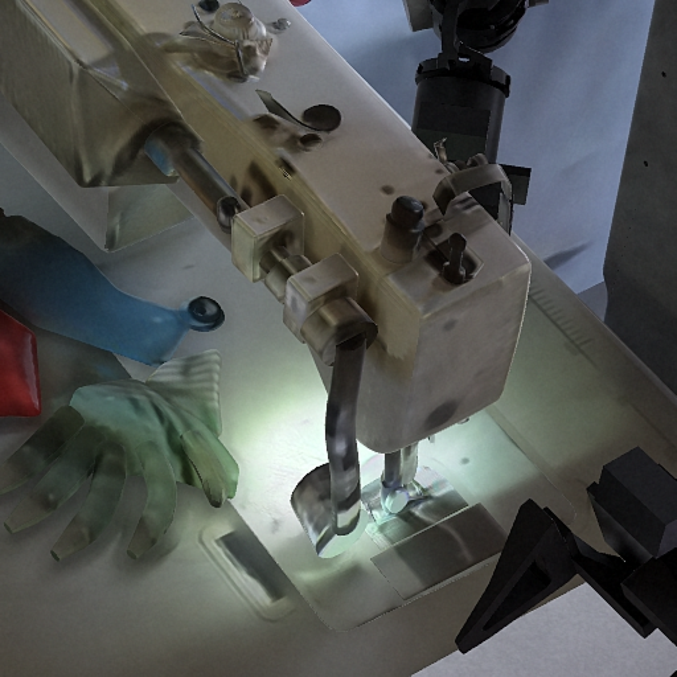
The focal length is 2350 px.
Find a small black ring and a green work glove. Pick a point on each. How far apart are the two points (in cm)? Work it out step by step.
Small black ring: pixel (196, 314), depth ≈ 150.4 cm
Green work glove: pixel (188, 425), depth ≈ 142.4 cm
Difference across the image ≈ 6.8 cm
Depth difference = 150.4 - 142.4 = 8.0 cm
Total distance = √(difference across the image² + depth difference²) = √(6.8² + 8.0²) = 10.5 cm
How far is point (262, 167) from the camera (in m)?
1.295
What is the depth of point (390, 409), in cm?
128.0
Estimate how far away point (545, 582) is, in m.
1.182
